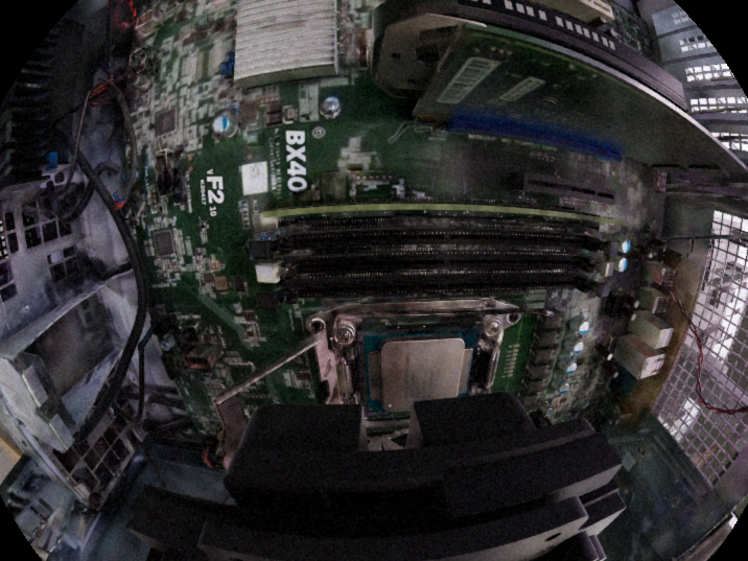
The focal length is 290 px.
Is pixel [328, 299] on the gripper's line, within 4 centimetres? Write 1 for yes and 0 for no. 0
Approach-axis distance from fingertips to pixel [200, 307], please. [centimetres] 1.2 centimetres.
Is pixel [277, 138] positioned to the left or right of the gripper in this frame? Pretty sure it's left.
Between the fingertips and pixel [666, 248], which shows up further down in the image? In the image, the fingertips appear further down.
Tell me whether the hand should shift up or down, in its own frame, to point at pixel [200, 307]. Shift up.
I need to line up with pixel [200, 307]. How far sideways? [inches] 3.5 inches left, more or less.
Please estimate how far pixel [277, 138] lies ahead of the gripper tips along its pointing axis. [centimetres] About 1.3 centimetres, forward only.
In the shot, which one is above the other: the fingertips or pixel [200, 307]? Pixel [200, 307] appears above the fingertips in the shot.
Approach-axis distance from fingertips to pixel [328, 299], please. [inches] Looks like 0.5 inches.
